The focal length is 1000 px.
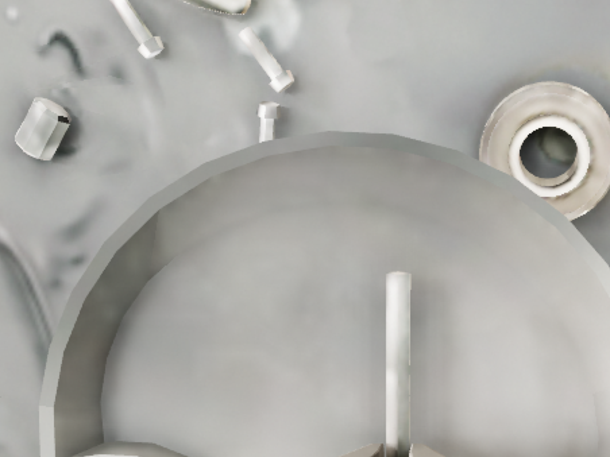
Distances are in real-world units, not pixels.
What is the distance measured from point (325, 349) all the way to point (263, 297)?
1.8 centimetres

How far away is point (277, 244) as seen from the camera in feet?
0.702

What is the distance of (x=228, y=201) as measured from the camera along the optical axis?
20.7 cm

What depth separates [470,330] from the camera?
8.43 inches

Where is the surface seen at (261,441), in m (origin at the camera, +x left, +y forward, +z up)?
(0.010, 0.222, -0.047)

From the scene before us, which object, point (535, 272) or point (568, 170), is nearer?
point (535, 272)

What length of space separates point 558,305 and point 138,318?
89 millimetres

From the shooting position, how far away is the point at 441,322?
216 millimetres

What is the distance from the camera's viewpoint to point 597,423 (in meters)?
0.209

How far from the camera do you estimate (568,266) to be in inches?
7.78

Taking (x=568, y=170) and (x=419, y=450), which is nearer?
(x=419, y=450)

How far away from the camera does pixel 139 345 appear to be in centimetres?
22.1

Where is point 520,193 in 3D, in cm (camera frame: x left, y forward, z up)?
(-4.2, 19.5, 0.7)

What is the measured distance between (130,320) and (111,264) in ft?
0.062

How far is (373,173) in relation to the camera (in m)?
0.203

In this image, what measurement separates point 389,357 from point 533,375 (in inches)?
1.43
